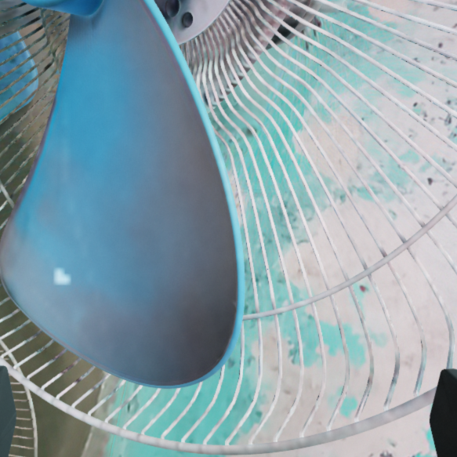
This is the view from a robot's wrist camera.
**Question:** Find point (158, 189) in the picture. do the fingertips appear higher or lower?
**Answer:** lower

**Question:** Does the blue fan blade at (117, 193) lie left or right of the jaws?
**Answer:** left

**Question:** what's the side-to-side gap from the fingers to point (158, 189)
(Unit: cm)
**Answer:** left by 2.1

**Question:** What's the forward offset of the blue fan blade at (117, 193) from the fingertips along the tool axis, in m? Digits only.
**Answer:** 0.122

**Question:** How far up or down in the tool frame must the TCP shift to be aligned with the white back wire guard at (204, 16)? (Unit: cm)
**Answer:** up by 4.5

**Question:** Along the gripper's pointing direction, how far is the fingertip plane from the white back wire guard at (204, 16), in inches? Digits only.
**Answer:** 6.7

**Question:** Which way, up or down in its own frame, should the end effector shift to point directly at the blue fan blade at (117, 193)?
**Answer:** down

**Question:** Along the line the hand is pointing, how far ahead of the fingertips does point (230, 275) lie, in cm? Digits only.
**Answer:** 6.1

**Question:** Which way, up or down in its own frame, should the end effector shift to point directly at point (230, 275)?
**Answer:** down

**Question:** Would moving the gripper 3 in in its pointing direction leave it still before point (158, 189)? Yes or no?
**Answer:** yes

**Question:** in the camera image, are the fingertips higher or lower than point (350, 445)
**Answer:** higher

